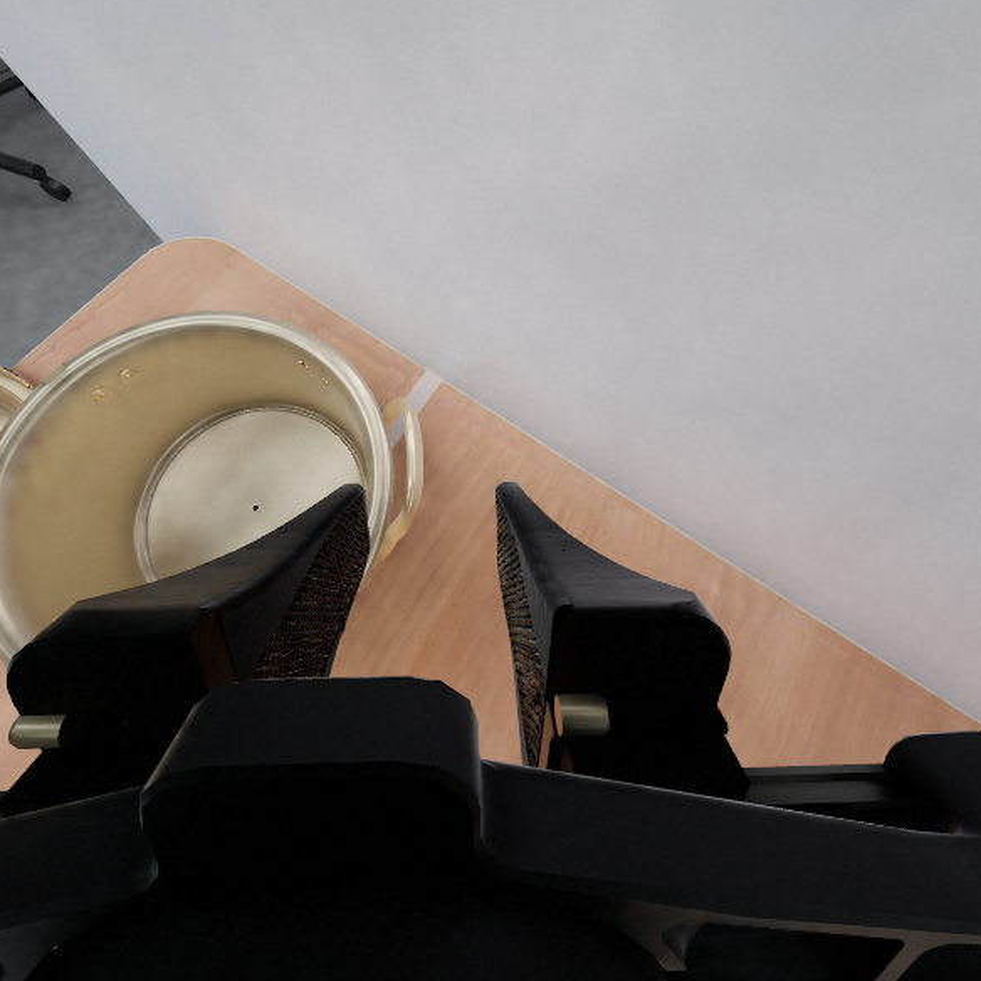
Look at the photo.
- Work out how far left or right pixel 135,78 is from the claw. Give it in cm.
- 13 cm left
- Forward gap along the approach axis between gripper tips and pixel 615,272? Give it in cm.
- 2 cm
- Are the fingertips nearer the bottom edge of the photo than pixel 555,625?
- No
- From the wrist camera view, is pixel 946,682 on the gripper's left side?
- No
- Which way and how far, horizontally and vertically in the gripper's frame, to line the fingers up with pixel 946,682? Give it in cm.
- 25 cm right / 13 cm down
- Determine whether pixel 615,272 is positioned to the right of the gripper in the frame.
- Yes
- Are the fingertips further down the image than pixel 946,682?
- No
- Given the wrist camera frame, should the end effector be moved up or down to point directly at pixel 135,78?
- Up
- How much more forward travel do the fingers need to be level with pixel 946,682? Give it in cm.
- 4 cm
